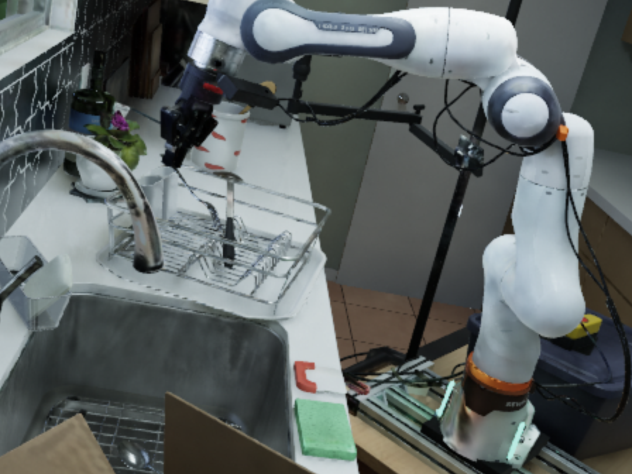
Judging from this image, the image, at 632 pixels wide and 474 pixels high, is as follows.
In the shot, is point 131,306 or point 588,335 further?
point 588,335

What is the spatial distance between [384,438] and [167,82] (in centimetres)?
185.2

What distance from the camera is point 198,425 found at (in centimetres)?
61.2

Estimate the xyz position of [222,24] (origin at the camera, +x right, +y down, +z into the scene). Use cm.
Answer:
(-14.9, -33.7, 126.8)

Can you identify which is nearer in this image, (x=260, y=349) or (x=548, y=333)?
(x=548, y=333)

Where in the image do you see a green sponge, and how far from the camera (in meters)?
(329, 421), 1.191 meters

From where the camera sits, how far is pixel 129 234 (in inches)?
64.94

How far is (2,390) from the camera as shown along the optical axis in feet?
3.74

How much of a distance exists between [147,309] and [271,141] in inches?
48.36

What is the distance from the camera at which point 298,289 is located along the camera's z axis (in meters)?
1.60

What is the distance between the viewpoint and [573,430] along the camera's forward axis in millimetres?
1590

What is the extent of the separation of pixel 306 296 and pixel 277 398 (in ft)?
0.84

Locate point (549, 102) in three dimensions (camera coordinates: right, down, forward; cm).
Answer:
(34.6, -20.0, 119.6)

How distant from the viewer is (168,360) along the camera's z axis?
1.51 m

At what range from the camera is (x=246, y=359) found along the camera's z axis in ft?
4.96

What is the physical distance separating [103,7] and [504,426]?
1.47m

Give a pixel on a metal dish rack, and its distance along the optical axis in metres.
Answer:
(192,260), 1.525 metres

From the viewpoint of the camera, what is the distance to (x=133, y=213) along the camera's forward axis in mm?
1007

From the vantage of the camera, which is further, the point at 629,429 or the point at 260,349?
the point at 629,429
